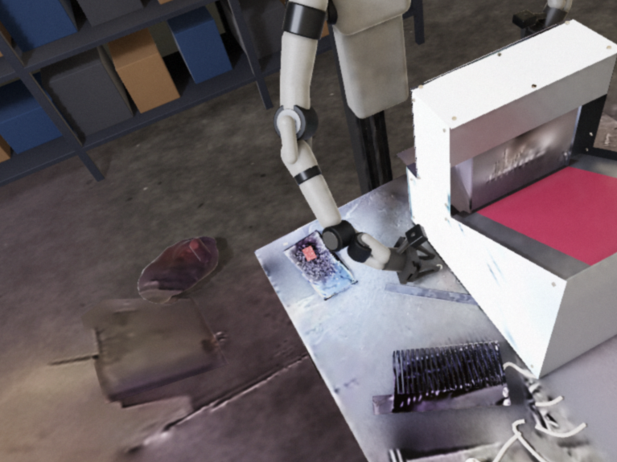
(1) Given 200 cm, is the large white machine at (511, 128) nearer the camera than that? Answer yes or no.
Solution: Yes
(2) Quick one: how much further out is the spot at pixel (161, 285) than the grey ruler at (469, 298), in centimetres?
Solution: The gap is 112 cm.
(3) How far is it from the spot at pixel (494, 308) over to the large white machine at (511, 128), in centimetres?
Solution: They're about 39 cm apart.
(4) Say which is nearer to the lens: the spot at pixel (494, 308) or the spot at pixel (384, 175).
Solution: The spot at pixel (494, 308) is in front.
(5) Find the real distance, not the image one, between the grey ruler at (469, 298) and the spot at pixel (161, 285). Give it in centimetres.
Solution: My estimate is 151 cm.
